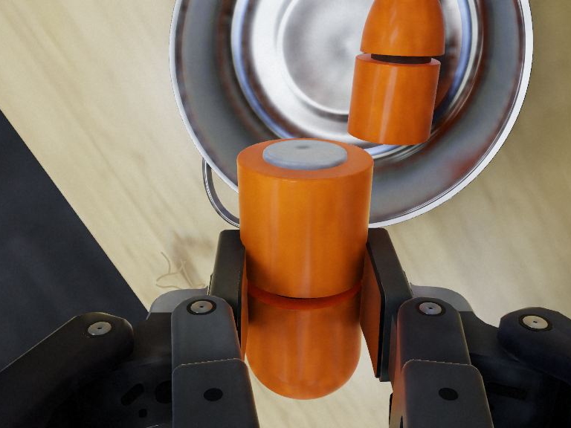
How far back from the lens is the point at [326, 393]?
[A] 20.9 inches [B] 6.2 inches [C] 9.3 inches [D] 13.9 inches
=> B
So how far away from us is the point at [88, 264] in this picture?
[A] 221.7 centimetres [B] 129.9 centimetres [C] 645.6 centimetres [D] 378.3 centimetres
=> B
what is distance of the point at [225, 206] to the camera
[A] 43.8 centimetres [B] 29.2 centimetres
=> B
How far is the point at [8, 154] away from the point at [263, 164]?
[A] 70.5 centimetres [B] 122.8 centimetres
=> B
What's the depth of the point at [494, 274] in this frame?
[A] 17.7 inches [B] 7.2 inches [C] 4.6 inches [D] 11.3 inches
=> D
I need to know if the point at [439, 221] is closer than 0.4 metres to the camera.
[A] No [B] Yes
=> B
